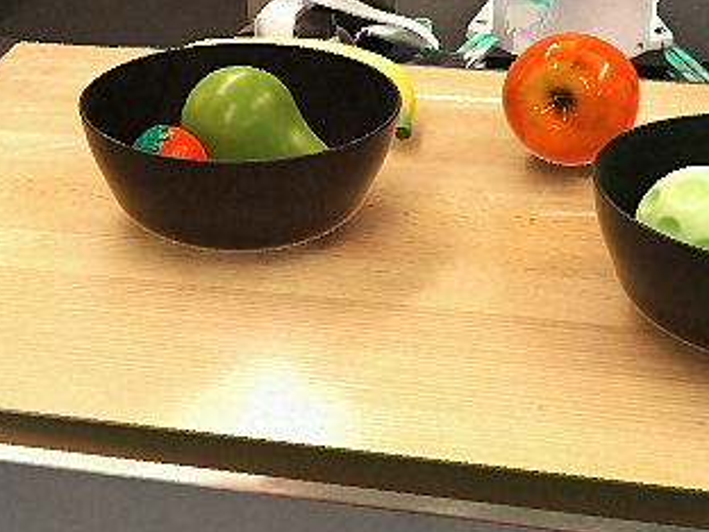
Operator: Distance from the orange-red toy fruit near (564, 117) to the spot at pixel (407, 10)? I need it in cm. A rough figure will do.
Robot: 70 centimeters.
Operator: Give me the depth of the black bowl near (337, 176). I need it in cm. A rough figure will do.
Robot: 70 centimeters.
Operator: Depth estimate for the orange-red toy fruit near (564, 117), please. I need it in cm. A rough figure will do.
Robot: 81 centimeters.
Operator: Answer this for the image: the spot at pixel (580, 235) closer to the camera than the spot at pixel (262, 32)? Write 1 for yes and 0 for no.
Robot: 1
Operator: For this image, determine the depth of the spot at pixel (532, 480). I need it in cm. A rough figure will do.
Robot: 58 centimeters.
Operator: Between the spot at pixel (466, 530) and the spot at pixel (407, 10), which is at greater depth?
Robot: The spot at pixel (407, 10).
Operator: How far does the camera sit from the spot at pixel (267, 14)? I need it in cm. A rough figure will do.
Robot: 126 centimeters.
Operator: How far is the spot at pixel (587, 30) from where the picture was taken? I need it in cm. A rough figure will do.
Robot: 127 centimeters.
